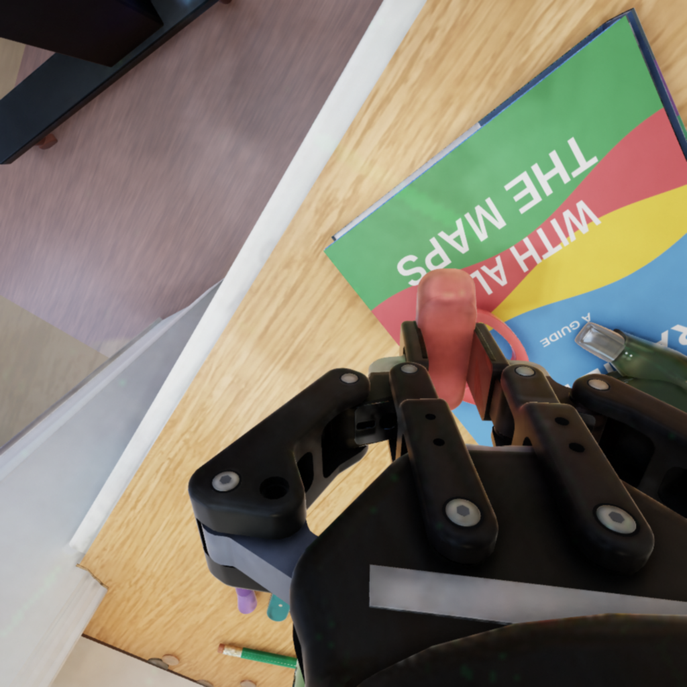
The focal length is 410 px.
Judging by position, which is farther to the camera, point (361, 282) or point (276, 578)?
point (361, 282)

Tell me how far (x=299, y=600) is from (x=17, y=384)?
150.8 cm

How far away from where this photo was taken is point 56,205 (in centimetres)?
98.1

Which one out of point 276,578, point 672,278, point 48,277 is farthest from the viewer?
point 48,277

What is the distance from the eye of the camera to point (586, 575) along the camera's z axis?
6.8 centimetres

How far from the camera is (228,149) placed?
0.899 metres

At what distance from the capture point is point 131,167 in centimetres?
93.0

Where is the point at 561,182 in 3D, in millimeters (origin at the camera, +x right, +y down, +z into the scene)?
(99, -74, 188)

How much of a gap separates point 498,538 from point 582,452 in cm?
2.6

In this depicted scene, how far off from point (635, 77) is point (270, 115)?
0.833 m

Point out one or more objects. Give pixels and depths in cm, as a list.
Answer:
- red scissors (515, 343): 21.5 cm
- green pencil (253, 655): 42.8 cm

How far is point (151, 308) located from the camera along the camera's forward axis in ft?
3.553

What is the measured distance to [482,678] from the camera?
0.036 meters

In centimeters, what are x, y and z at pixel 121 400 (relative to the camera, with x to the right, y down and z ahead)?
(-30.4, 7.7, 56.3)

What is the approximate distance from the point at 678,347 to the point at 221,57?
36.87 inches

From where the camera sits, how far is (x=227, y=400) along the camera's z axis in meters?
0.295

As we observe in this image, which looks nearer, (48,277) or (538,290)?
(538,290)

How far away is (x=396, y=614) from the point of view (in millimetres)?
62
